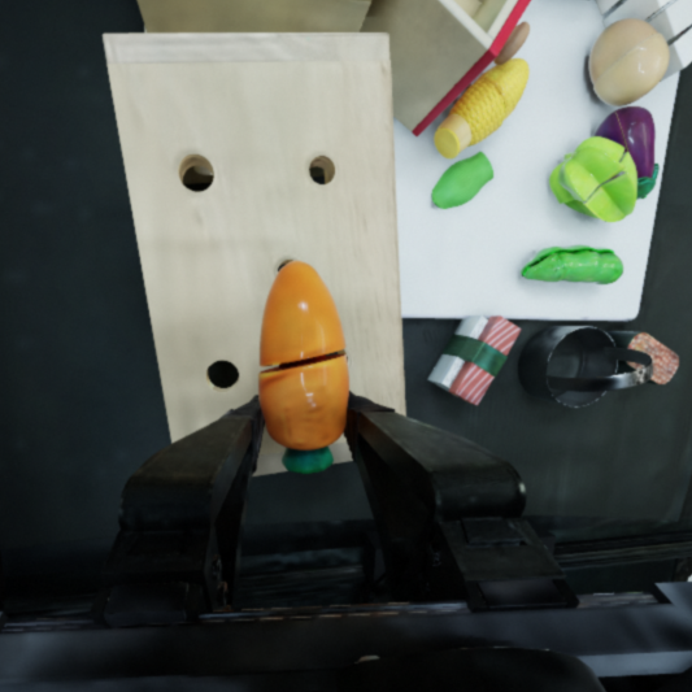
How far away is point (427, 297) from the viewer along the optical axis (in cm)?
33.4

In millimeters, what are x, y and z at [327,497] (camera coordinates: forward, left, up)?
(323, 24, -152)

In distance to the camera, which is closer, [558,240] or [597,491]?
[558,240]

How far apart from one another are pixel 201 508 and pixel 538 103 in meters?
0.417

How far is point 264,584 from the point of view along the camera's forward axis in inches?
11.44

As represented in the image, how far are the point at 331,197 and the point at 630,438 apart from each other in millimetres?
437

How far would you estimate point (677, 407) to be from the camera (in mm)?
446

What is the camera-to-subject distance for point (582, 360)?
0.402 meters

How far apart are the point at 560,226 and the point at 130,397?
41.7 cm

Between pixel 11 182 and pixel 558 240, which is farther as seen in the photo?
pixel 558 240

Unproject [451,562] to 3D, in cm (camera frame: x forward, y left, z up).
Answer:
(7.0, -2.0, -4.5)

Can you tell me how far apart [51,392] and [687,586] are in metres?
0.352

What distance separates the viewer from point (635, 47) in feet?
1.091

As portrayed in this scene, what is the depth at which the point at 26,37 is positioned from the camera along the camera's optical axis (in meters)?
0.231

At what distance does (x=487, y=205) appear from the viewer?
0.347 meters

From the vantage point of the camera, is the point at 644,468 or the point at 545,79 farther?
the point at 644,468

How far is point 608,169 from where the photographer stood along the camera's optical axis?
1.086ft
